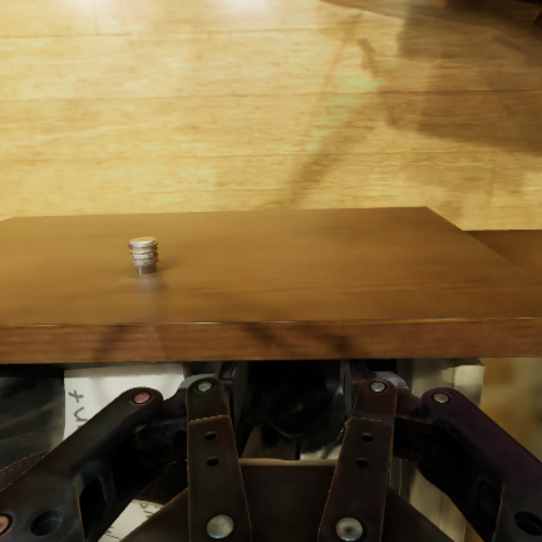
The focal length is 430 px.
Say whether the spot at pixel column 9, row 277 is less than 200 millimetres from the pincer tips. Reply YES or NO.
=> YES
Estimate the sideways and vertical offset of the spot at pixel column 246, row 408 from the gripper's line of sight. (in mm) Say it as you would aloud.
=> Left by thirty millimetres; down by seventy-one millimetres
The spot at pixel column 132, row 266 sits on which side of the fingers, left or right?
=> Left
